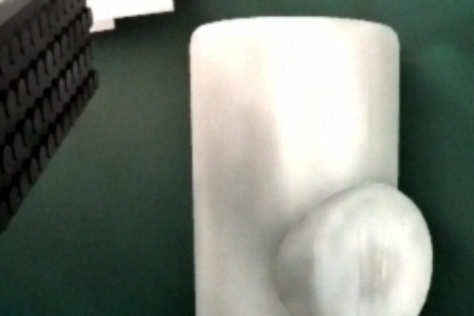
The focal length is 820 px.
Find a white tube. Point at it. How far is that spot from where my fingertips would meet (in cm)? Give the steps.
Where the fingertips would meet: at (293, 26), depth ≈ 13.1 cm
White tube: at (305, 98), depth ≈ 15.6 cm
Forward = object depth − fingertip depth = 15.6 − 13.1 = 2.5 cm
Right of the fingertips ≈ 0.2 cm
Down from the fingertips ≈ 0.7 cm
Straight-line distance = √(forward² + right² + down²) = √(2.5² + 0.2² + 0.7²) = 2.6 cm
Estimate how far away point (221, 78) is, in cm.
16.1
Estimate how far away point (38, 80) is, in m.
0.097
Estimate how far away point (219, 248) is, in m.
0.166
